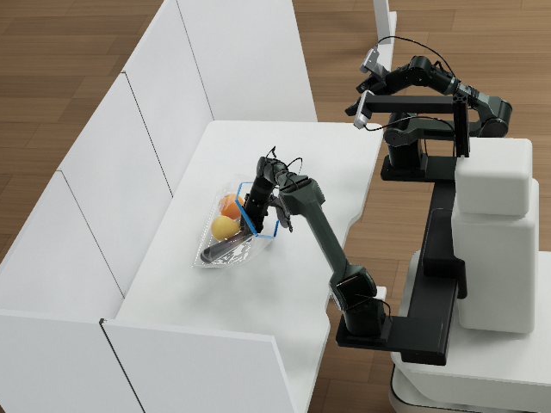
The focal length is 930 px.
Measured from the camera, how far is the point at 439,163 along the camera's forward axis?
266.7 centimetres

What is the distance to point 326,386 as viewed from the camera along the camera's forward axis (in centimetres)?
314.3

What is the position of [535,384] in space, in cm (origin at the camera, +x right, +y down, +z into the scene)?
(66.7, 45.7, 237.4)

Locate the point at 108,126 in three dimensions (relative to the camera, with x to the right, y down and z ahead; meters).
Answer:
(-0.447, -0.213, 2.479)

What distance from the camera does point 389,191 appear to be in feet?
12.384

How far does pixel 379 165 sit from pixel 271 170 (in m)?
1.538

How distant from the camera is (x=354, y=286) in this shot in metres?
2.159

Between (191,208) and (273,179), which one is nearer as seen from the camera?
(273,179)

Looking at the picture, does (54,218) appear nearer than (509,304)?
Yes

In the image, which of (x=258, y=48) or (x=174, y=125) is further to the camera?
(x=258, y=48)

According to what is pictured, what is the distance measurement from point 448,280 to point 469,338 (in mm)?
237

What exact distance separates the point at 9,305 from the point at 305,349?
2.396 ft

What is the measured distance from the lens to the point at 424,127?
8.341ft

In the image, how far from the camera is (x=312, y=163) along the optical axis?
2.850 m

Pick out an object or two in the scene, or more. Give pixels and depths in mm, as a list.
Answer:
- clear zip bag (244,240): 2515 mm

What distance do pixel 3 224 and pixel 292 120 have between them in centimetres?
149.0

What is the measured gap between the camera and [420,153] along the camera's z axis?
2.637 meters

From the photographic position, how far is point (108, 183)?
8.180 ft
